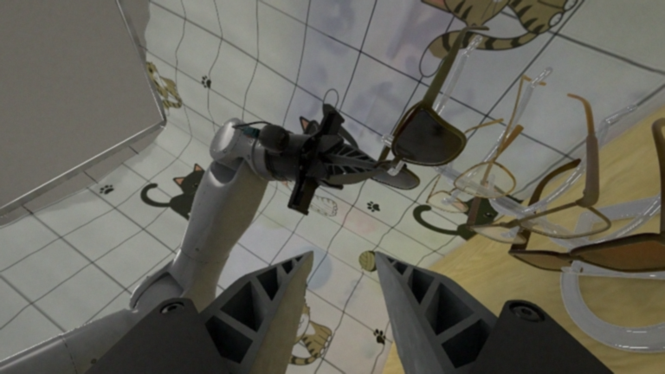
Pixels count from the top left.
nearer the camera? the brown slim frame glasses at [577, 217] or pixel [101, 347] the brown slim frame glasses at [577, 217]
Judge whether the thin gold wire frame glasses at [489, 183] lies more than 0.1 meters away from the camera. yes
I want to know how far the olive brown sunglasses at [427, 138] is from the camera. around 0.203 meters
Tell me the distance from the camera to pixel [301, 267]. around 0.092 meters
